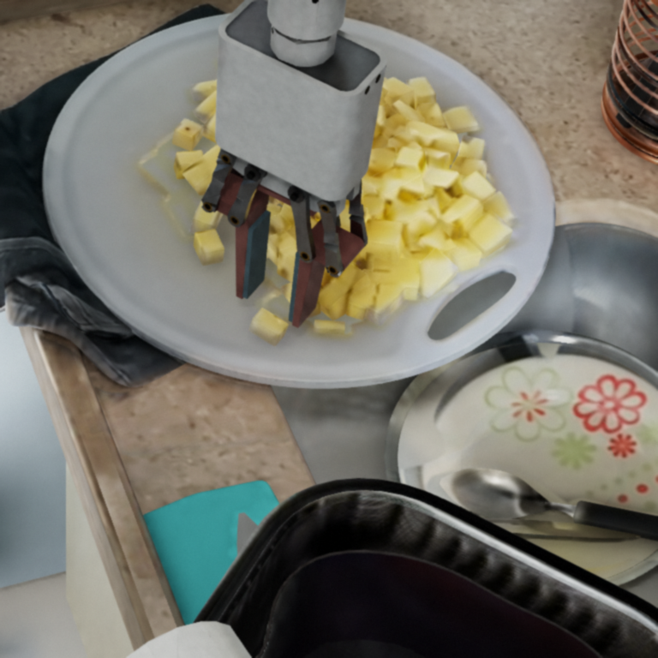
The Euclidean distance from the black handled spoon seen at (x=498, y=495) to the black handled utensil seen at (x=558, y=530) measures 0.05 meters.
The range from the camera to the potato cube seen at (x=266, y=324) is 1.33 meters.
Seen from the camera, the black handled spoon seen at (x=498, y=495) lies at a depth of 1.45 meters.
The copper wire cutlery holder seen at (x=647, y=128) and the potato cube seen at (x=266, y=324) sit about 0.32 meters from each other.
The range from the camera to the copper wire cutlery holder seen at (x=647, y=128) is 1.49 meters.
